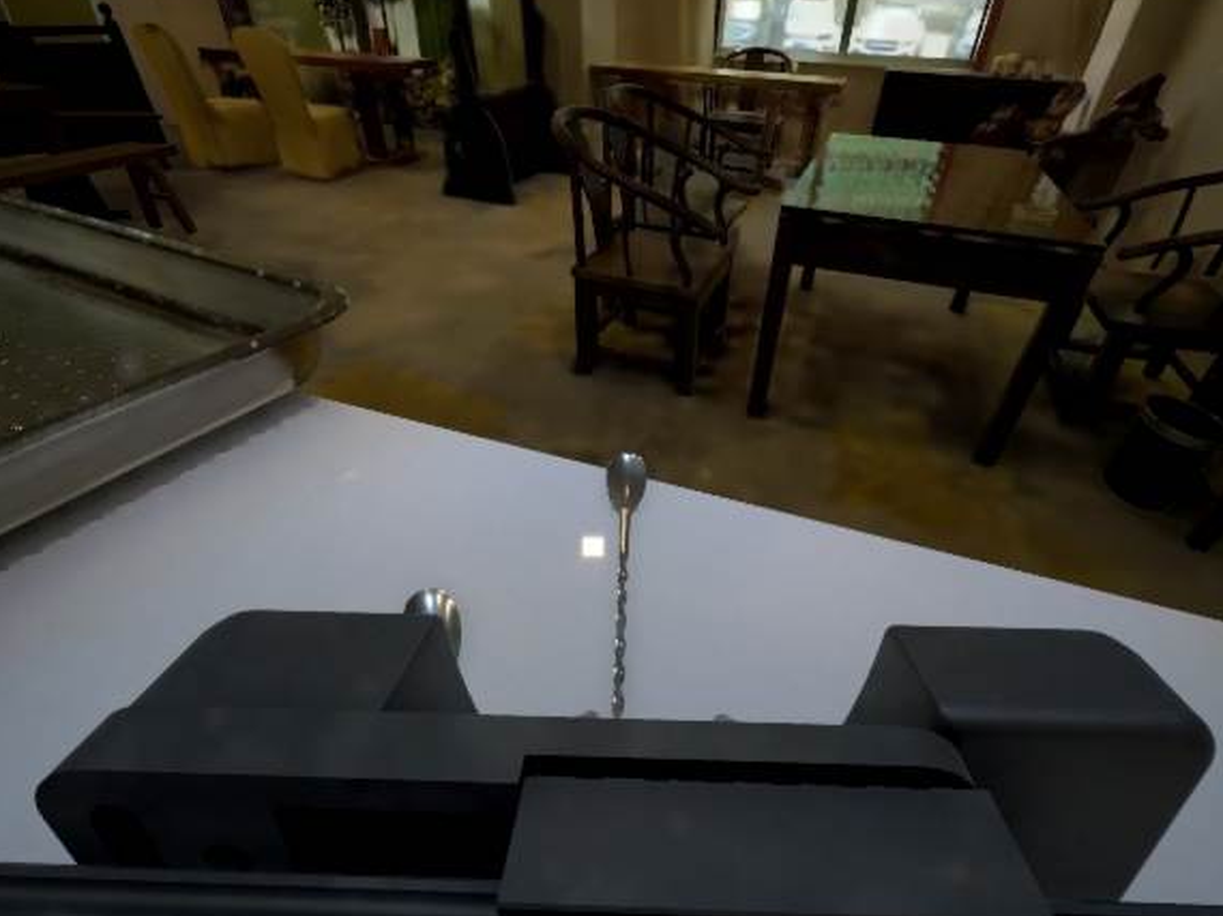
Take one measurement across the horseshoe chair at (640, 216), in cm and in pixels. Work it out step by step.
True size ≈ 88.2 cm
Endpoints: (605, 358), (661, 135)
Size in pixels = √((661 − 605)² + (358 − 135)²) = 230 px
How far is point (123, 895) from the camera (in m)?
0.037
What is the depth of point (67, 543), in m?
0.244
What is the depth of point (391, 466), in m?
0.292
